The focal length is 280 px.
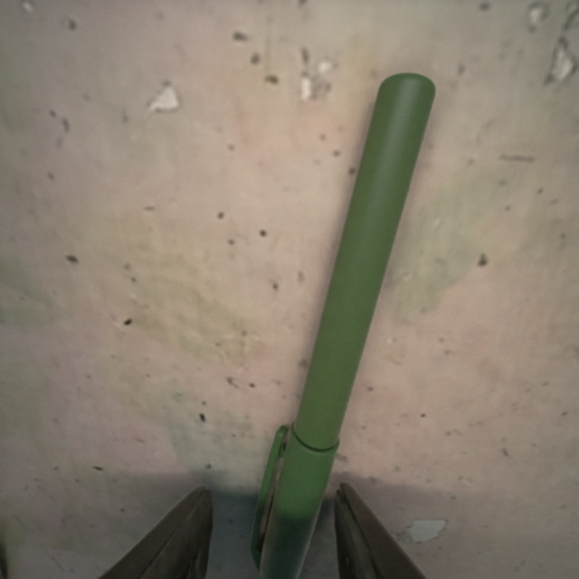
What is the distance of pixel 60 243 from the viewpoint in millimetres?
71

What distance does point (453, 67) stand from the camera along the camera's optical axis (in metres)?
0.05

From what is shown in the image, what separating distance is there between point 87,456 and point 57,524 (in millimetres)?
38

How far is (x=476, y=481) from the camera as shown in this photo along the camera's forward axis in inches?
3.23

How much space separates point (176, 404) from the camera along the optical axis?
0.08m

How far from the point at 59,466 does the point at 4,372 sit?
37 millimetres

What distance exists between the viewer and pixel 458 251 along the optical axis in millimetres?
64

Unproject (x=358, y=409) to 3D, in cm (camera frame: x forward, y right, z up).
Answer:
(7.8, 1.9, -3.3)

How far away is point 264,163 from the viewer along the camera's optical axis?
6.2cm

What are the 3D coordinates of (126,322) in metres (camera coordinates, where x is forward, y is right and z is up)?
(0.076, -0.044, -0.009)

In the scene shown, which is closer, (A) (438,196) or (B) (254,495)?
(A) (438,196)

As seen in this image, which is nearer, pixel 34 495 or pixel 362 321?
pixel 362 321

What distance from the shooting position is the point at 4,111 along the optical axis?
63 mm

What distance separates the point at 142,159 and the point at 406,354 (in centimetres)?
7.8

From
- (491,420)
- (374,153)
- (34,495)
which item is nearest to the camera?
(374,153)

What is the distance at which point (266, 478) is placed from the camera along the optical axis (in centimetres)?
8.1
